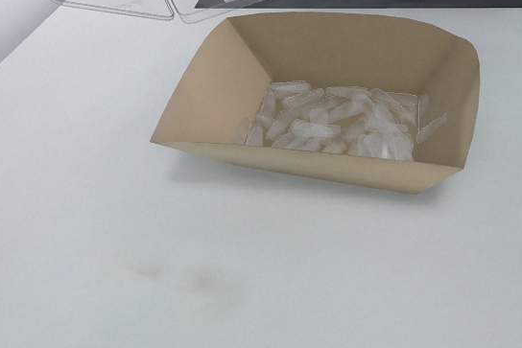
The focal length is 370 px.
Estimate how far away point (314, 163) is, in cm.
20.4
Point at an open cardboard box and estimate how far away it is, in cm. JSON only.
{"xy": [281, 42], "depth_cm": 28.1}
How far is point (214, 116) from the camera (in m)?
0.24
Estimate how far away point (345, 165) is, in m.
0.20
